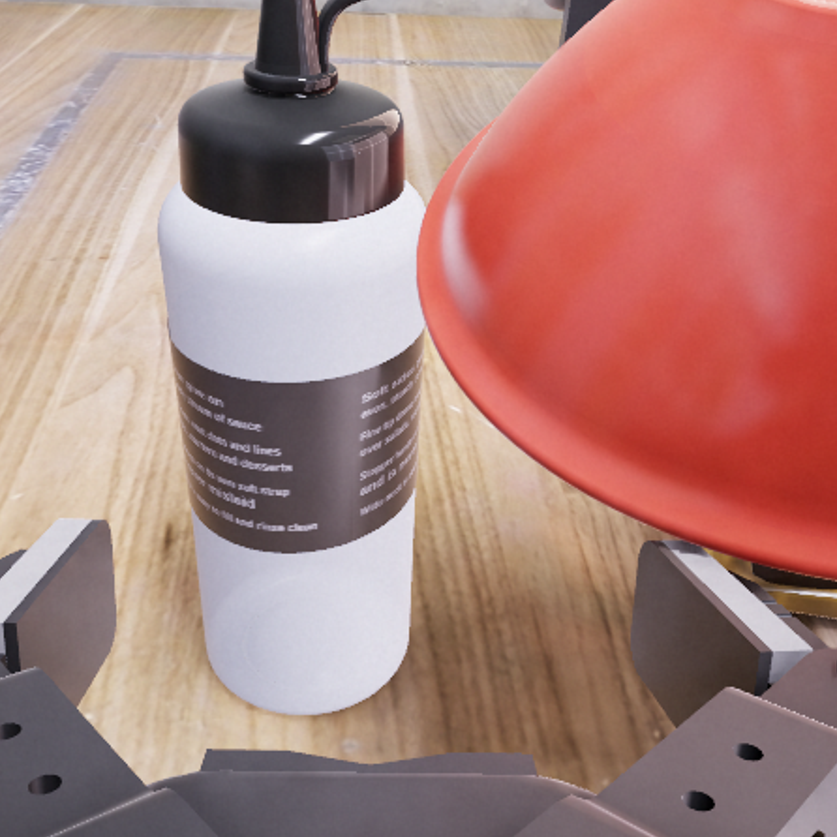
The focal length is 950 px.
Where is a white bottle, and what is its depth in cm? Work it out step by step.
Position in the image: (286, 593)
Edge pixels: (182, 447), (418, 447)
Apparent size = 418 - 182 = 236 px
Actual size ≈ 5.7 cm
Distance = focal length · actual size / apparent size = 950 · 5.7 / 236 = 22.9 cm
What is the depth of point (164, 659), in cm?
28.2
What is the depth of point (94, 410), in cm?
39.0
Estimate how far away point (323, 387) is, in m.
0.203
